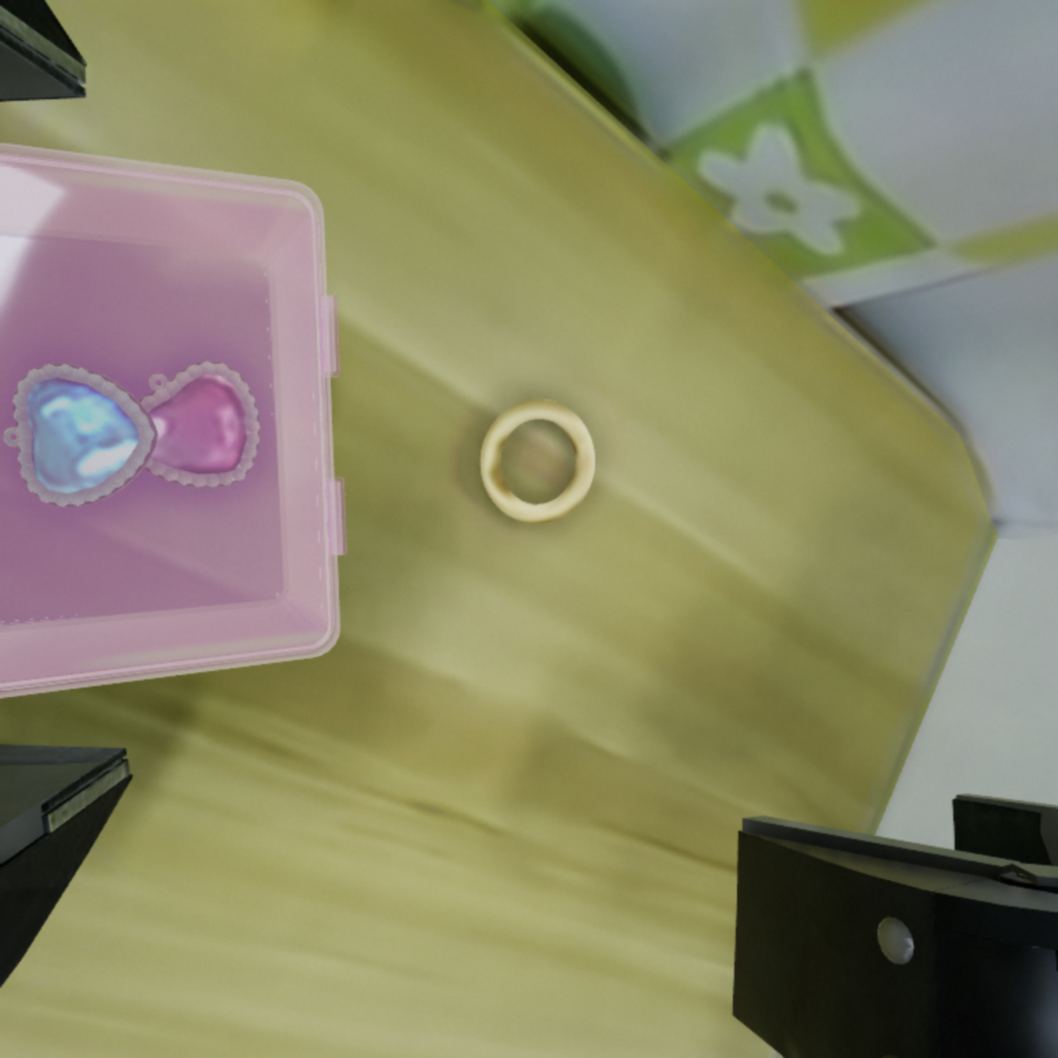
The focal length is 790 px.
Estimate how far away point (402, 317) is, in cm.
23.0
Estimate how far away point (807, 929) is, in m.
0.102
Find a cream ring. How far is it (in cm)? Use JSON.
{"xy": [557, 511], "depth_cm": 25.1}
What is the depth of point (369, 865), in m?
0.242
